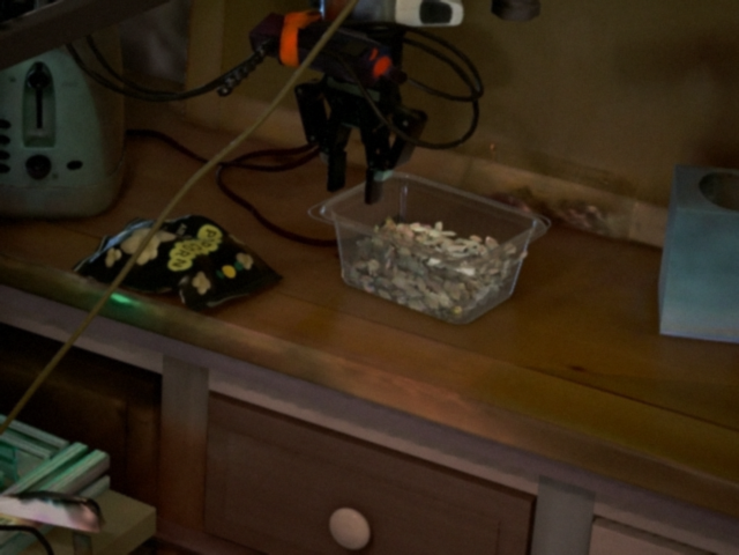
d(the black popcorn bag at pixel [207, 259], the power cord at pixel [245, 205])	0.2 m.
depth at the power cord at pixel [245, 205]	2.3 m.
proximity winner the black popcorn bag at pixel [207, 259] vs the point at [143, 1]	The point at [143, 1].
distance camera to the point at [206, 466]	2.2 m.
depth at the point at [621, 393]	2.0 m.
